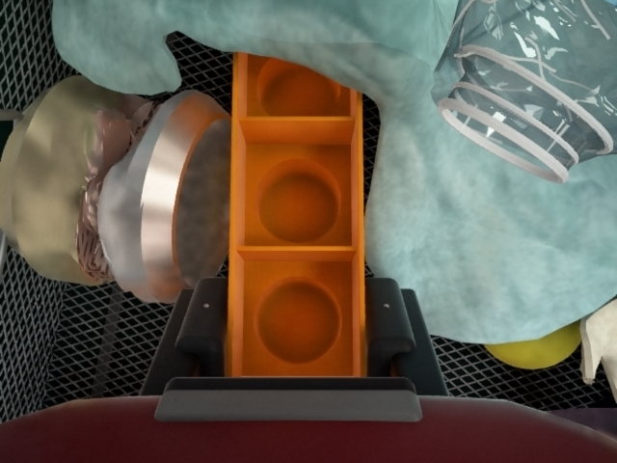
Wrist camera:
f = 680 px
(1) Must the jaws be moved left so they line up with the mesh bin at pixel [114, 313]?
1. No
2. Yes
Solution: 2
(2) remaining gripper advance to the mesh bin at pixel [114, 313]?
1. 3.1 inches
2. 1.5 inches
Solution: 2
